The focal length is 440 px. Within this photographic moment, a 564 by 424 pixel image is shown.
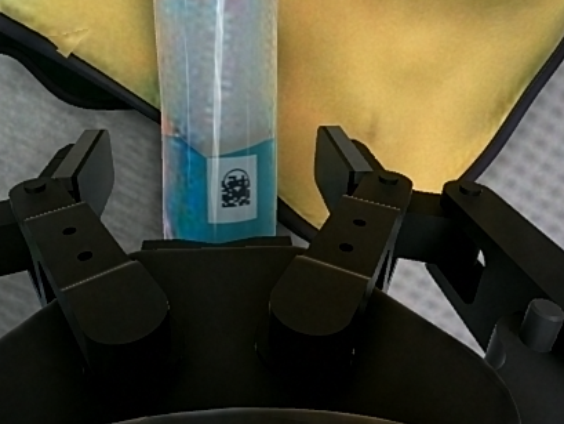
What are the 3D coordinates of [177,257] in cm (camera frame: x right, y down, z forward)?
(-2.1, 0.8, 8.5)

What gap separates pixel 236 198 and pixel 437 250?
0.071m

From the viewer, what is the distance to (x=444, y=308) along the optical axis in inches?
9.74

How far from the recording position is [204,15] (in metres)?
0.133

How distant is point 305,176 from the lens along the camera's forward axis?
202mm

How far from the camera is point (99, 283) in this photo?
65mm

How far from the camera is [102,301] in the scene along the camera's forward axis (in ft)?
0.204

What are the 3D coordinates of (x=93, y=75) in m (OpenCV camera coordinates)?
(-0.072, -0.052, 0.152)

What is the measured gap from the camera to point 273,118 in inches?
6.35

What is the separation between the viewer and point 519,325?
3.39 inches

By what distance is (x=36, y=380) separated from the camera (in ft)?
0.199

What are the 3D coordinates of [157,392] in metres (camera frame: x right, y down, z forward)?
(-0.017, 0.024, 0.061)

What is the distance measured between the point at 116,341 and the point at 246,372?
1.9 cm

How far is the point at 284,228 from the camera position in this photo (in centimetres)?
21.9
